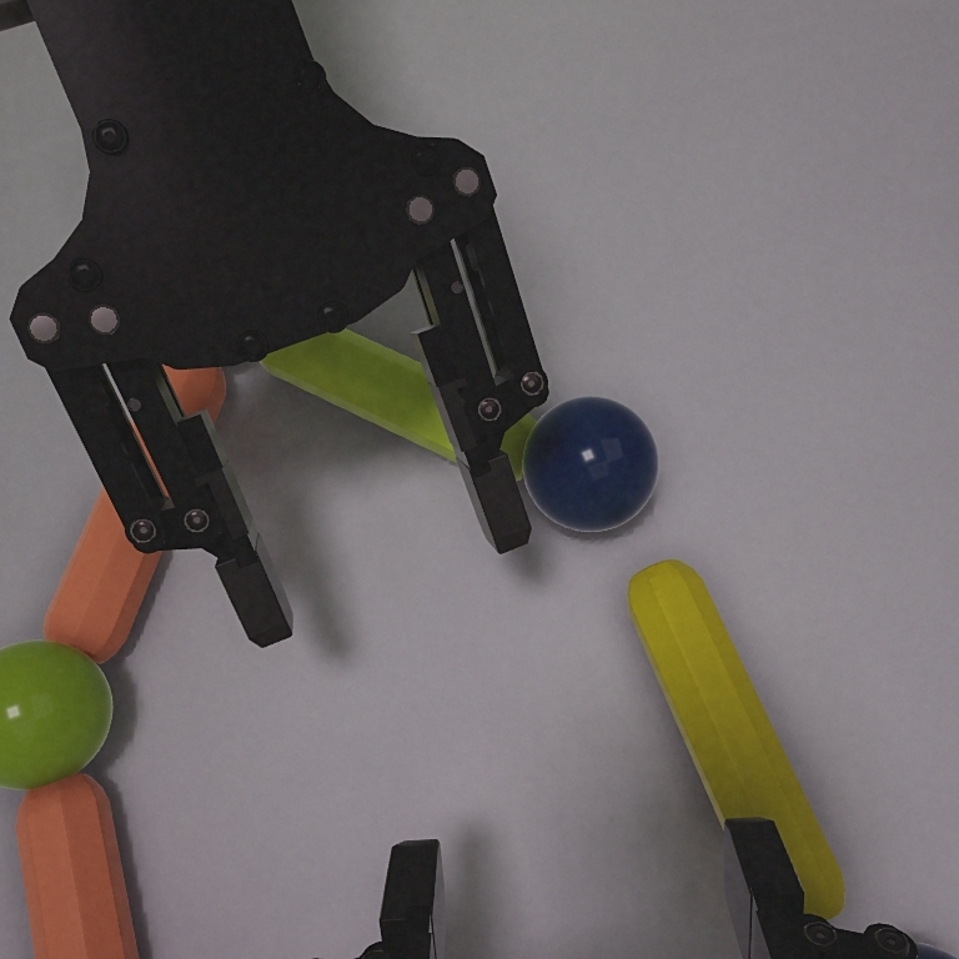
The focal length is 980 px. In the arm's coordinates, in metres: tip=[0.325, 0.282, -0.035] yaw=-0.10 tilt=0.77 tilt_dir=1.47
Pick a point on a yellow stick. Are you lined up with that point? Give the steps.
Yellow stick: at (723, 706)
Where the gripper would land if lowered straight down: (577, 872)
Offset right in the image ~ 0.035 m
Offset up in the image ~ 0.032 m
Image right, in the arm's axes = (cos(yaw), sin(yaw)) = (cos(-0.10), sin(-0.10)) = (0.995, -0.100)
Image up, in the arm's axes = (-sin(yaw), cos(yaw)) = (0.100, 0.995)
Move = offset right * image right + offset up * image up = 0.035 * (0.995, -0.100) + 0.032 * (0.100, 0.995) = (0.038, 0.028) m
New position = tip + move = (0.325, 0.282) + (0.038, 0.028) = (0.363, 0.310) m
Distance to move = sqrt(0.038**2 + 0.028**2) = 0.047 m
Lined up (within 0.02 m)? 0.047 >= 0.02, so no
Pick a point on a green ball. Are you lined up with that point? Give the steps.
Green ball: at (64, 718)
Where the gripper would land if lowered straight down: (577, 872)
Offset right in the image ~ -0.110 m
Offset up in the image ~ 0.038 m
Image right, in the arm's axes = (cos(yaw), sin(yaw)) = (cos(-0.10), sin(-0.10)) = (0.995, -0.100)
Image up, in the arm's axes = (-sin(yaw), cos(yaw)) = (0.100, 0.995)
Move = offset right * image right + offset up * image up = -0.110 * (0.995, -0.100) + 0.038 * (0.100, 0.995) = (-0.106, 0.049) m
New position = tip + move = (0.325, 0.282) + (-0.106, 0.049) = (0.219, 0.331) m
Distance to move = sqrt((-0.106)**2 + 0.049**2) = 0.117 m
Lined up (within 0.02 m)? 0.117 >= 0.02, so no
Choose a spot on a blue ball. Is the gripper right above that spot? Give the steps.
Blue ball: at (597, 483)
Where the gripper would land if lowered straight down: (577, 872)
Offset right in the image ~ 0.012 m
Offset up in the image ~ 0.084 m
Image right, in the arm's axes = (cos(yaw), sin(yaw)) = (cos(-0.10), sin(-0.10)) = (0.995, -0.100)
Image up, in the arm's axes = (-sin(yaw), cos(yaw)) = (0.100, 0.995)
Move = offset right * image right + offset up * image up = 0.012 * (0.995, -0.100) + 0.084 * (0.100, 0.995) = (0.020, 0.082) m
New position = tip + move = (0.325, 0.282) + (0.020, 0.082) = (0.345, 0.364) m
Distance to move = sqrt(0.020**2 + 0.082**2) = 0.084 m
Lined up (within 0.02 m)? 0.084 >= 0.02, so no
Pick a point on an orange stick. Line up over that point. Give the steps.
Orange stick: at (78, 853)
Where the gripper would land if lowered straight down: (577, 872)
Offset right in the image ~ -0.110 m
Offset up in the image ~ 0.010 m
Image right, in the arm's axes = (cos(yaw), sin(yaw)) = (cos(-0.10), sin(-0.10)) = (0.995, -0.100)
Image up, in the arm's axes = (-sin(yaw), cos(yaw)) = (0.100, 0.995)
Move = offset right * image right + offset up * image up = -0.110 * (0.995, -0.100) + 0.010 * (0.100, 0.995) = (-0.108, 0.021) m
New position = tip + move = (0.325, 0.282) + (-0.108, 0.021) = (0.217, 0.303) m
Distance to move = sqrt((-0.108)**2 + 0.021**2) = 0.110 m
Lined up to begin with (within 0.02 m)? 0.110 >= 0.02, so no
